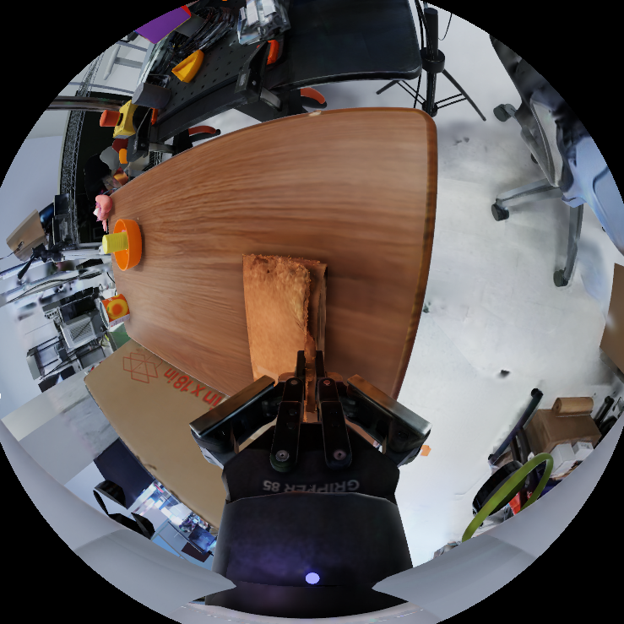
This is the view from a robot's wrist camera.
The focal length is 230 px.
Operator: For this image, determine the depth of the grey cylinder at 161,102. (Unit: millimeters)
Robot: Relative to the camera, the grey cylinder at 161,102 sits at a depth of 215 mm.
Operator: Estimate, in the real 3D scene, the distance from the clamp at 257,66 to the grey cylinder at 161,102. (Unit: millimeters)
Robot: The distance from the clamp at 257,66 to the grey cylinder at 161,102 is 223 mm.
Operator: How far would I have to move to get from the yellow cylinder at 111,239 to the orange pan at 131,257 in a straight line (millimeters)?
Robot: The Euclidean distance from the yellow cylinder at 111,239 to the orange pan at 131,257 measures 48 mm.
